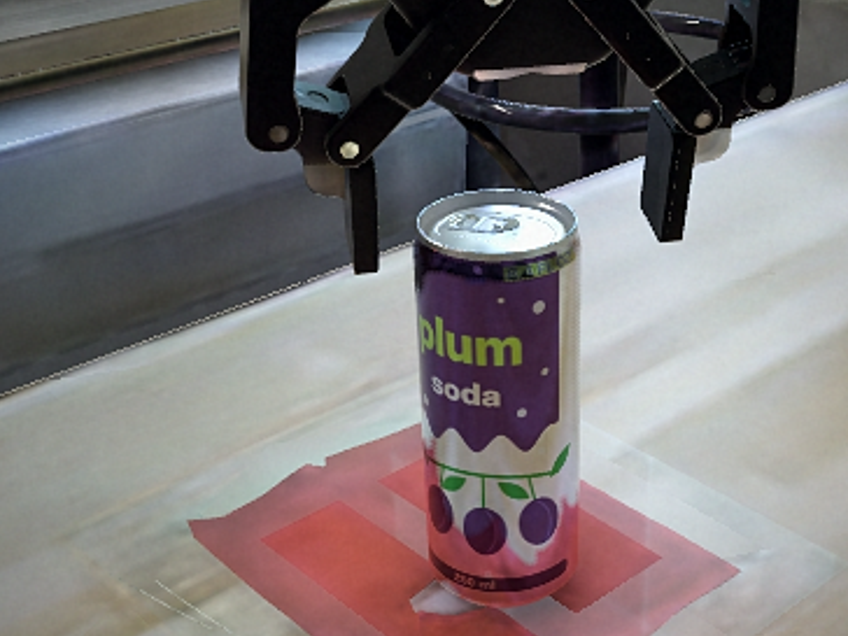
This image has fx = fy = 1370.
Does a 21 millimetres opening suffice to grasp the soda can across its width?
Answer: nope
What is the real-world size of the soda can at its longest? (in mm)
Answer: 140 millimetres
